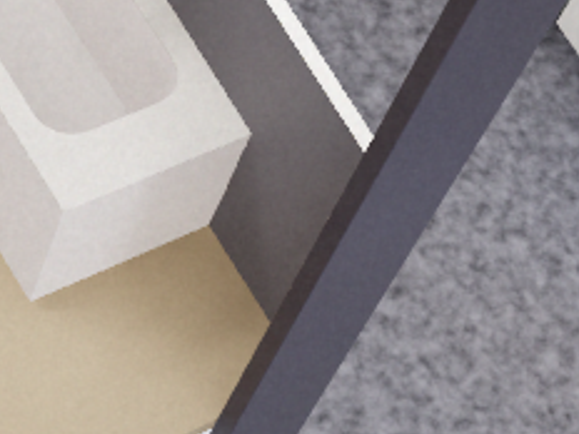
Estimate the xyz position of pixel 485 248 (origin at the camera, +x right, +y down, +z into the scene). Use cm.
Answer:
(14.6, 2.3, 200.5)

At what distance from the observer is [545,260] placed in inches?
79.25

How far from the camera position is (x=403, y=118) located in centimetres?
110.0

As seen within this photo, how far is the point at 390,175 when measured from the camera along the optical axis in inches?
45.13

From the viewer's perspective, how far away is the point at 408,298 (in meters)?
1.97

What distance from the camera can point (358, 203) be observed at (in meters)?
1.16

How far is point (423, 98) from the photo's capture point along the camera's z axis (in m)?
1.08

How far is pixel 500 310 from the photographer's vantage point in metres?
1.98

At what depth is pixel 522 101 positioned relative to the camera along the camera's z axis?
207.8 centimetres

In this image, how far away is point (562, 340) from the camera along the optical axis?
6.507 ft
